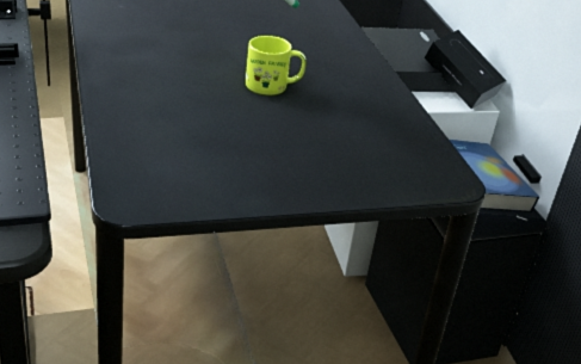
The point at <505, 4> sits 2.12 m from the camera.
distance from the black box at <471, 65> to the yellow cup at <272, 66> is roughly 0.71 m
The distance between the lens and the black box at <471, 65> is 2.10 m.
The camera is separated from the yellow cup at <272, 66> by 1.62 m.
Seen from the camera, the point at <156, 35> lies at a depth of 1.84 m.
